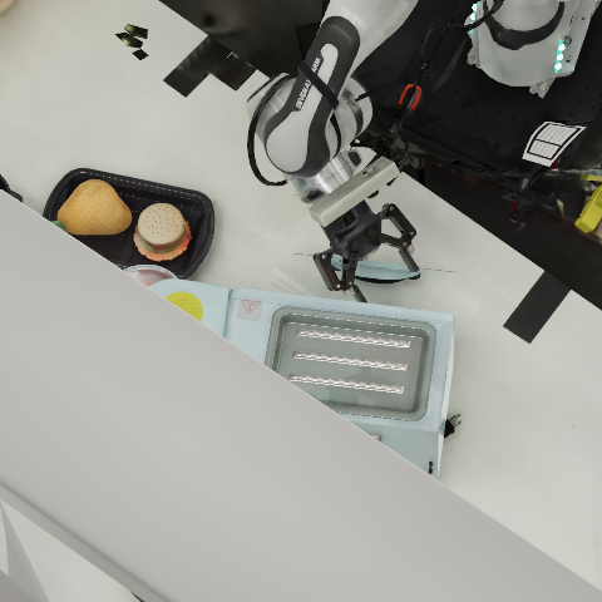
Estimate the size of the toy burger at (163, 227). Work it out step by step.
Actual span ≈ 8.6 cm
Edge pixels: (163, 203), (163, 260)
Span in pixels = 260 - 203 = 57 px
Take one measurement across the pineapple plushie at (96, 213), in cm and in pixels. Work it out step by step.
Actual span ≈ 9.4 cm
Edge pixels: (70, 196), (122, 231)
Span in pixels = sqrt((122 - 70)^2 + (231 - 196)^2) = 63 px
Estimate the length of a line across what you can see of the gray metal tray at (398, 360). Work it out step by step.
Actual span ≈ 23.0 cm
Edge pixels: (266, 354), (431, 373)
Span in pixels = sqrt((431 - 266)^2 + (373 - 354)^2) = 166 px
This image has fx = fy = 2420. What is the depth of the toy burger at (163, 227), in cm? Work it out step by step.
Distance from the camera = focal length * actual span / span in pixels = 2420 * 8.6 / 57 = 365.1 cm
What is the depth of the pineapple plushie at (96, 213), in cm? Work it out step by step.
Distance from the camera = focal length * actual span / span in pixels = 2420 * 9.4 / 63 = 361.1 cm
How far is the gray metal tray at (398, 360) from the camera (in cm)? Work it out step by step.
Distance from the camera = focal length * actual span / span in pixels = 2420 * 23.0 / 166 = 335.3 cm
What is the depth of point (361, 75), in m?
3.83
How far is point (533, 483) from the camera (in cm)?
347.6
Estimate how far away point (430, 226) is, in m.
3.65
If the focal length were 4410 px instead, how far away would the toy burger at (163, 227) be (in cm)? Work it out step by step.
Distance from the camera = focal length * actual span / span in pixels = 4410 * 8.6 / 57 = 665.4 cm
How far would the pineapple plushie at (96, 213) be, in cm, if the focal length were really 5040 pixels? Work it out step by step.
Distance from the camera = focal length * actual span / span in pixels = 5040 * 9.4 / 63 = 752.0 cm
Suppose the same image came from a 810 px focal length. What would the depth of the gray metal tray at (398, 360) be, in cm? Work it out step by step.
Distance from the camera = focal length * actual span / span in pixels = 810 * 23.0 / 166 = 112.2 cm
